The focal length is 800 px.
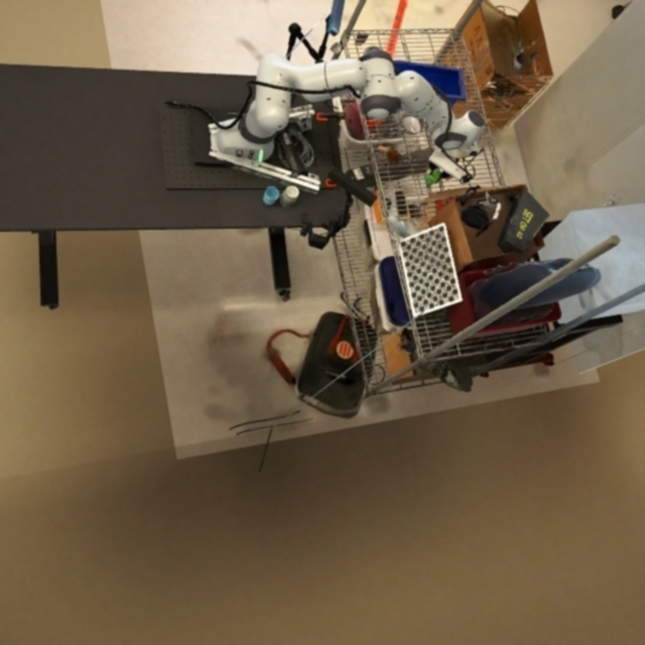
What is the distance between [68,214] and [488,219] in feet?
4.721

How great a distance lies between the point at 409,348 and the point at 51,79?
1666mm

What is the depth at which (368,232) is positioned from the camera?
3435 mm

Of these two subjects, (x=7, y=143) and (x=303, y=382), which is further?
(x=303, y=382)

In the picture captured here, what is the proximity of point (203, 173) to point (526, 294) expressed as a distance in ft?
4.003

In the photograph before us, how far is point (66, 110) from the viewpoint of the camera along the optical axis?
2720 millimetres

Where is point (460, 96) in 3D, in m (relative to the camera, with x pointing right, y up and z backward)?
(0.529, 0.870, -3.076)

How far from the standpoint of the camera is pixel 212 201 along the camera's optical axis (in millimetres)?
2776

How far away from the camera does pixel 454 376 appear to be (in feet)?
10.693

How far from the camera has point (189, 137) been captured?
2808 mm

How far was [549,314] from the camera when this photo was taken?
2886 mm

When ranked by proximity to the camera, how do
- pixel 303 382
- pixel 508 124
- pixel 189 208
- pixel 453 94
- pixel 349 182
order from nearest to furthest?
pixel 349 182
pixel 189 208
pixel 453 94
pixel 303 382
pixel 508 124

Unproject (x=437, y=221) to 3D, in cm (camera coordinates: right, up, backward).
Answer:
(42.9, 37.6, -297.1)

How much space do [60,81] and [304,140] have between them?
34.09 inches

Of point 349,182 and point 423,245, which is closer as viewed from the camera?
point 349,182

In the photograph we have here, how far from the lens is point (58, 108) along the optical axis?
2.715 meters

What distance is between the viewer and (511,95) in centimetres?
377.1
